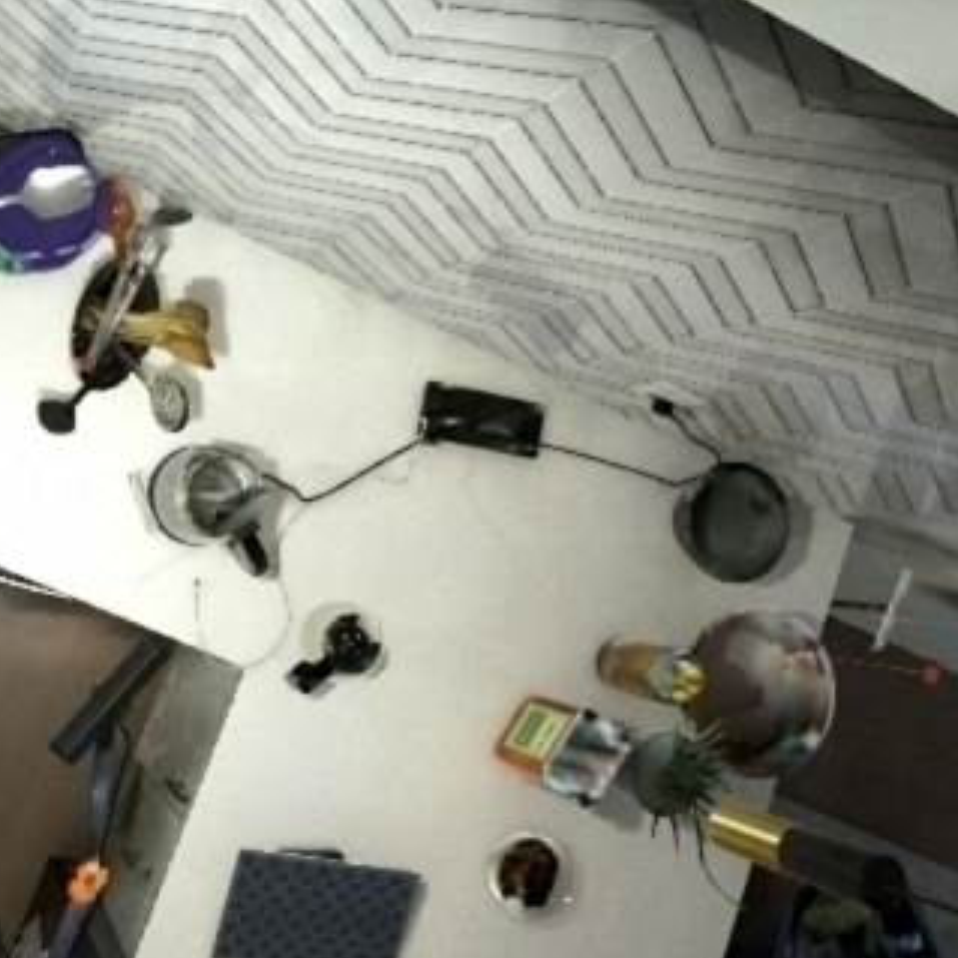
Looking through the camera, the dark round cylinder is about 2.54 m away.
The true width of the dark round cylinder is 0.20 m.
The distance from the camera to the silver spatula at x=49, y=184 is 2.07 m.
